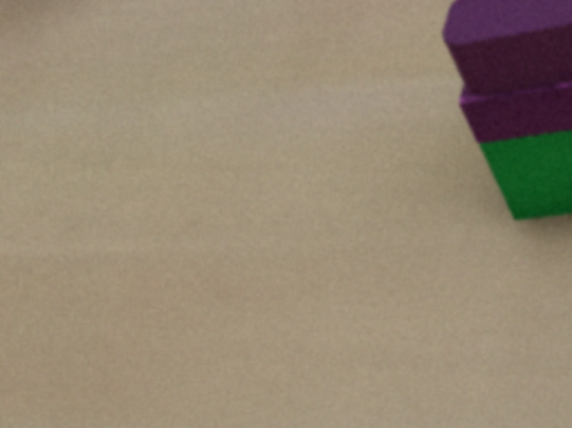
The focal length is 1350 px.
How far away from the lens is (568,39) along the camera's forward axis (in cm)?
40.6

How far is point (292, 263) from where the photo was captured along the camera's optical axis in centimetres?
50.5

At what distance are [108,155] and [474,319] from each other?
0.749 feet

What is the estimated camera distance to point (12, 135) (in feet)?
2.177

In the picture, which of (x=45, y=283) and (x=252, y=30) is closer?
(x=45, y=283)

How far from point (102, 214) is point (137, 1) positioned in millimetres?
167

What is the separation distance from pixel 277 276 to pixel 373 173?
0.057 meters

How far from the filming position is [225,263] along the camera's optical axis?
52.3 centimetres

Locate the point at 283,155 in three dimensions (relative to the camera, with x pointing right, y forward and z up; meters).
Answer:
(-0.001, 0.556, 0.024)

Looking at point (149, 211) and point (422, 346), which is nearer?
point (422, 346)

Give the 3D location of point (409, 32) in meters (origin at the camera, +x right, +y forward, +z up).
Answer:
(0.053, 0.580, 0.078)

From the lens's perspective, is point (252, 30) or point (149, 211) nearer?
point (149, 211)

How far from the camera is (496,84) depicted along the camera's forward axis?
42.7cm

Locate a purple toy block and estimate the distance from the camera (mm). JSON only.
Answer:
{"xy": [528, 84], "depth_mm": 423}

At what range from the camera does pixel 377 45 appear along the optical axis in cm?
58.3

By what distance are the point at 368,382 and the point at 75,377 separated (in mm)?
125

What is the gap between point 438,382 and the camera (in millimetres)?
433

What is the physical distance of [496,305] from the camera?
445mm
